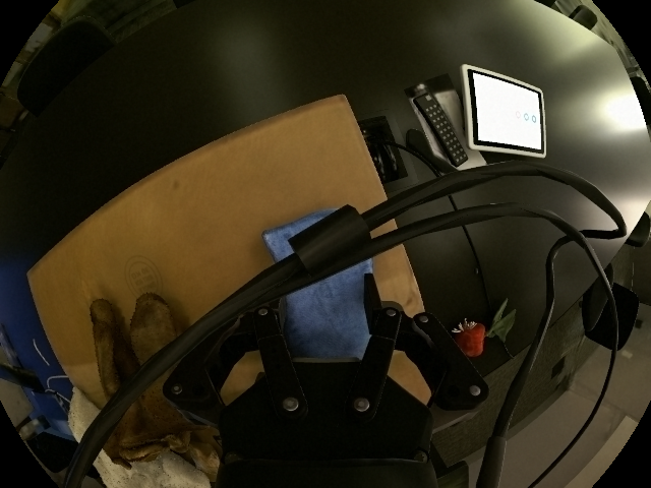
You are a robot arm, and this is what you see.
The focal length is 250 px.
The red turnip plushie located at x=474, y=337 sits 42.8 centimeters from the gripper's fingertips.
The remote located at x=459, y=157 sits 43.2 centimeters from the gripper's fingertips.
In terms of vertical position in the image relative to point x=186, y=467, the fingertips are further up.
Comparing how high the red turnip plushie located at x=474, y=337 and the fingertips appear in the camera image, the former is lower.
